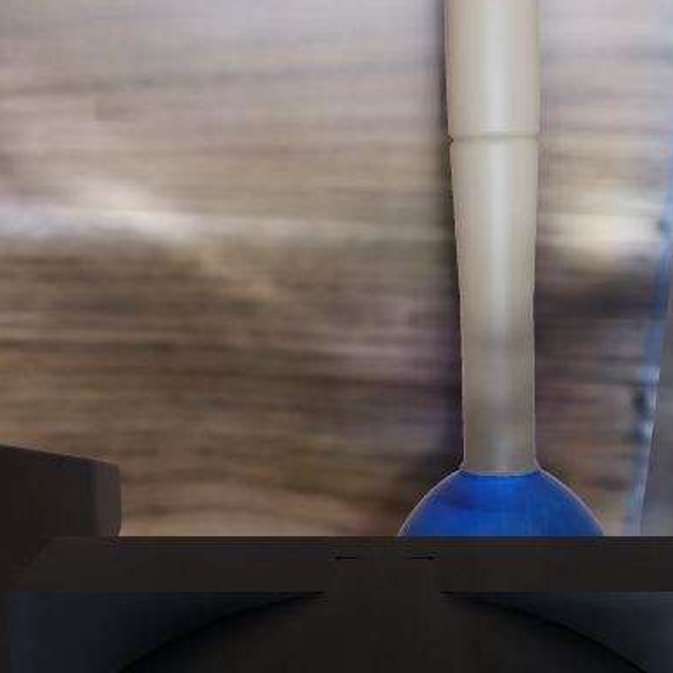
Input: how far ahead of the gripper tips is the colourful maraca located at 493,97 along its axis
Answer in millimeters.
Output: 63 mm along the approach axis.
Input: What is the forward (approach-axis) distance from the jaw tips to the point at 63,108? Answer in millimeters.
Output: 83 mm ahead.
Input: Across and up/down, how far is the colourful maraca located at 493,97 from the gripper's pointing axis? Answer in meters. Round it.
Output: It's 0.02 m to the right and 0.06 m up in the gripper's frame.
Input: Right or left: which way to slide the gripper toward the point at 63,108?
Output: It's left for the point at 63,108.
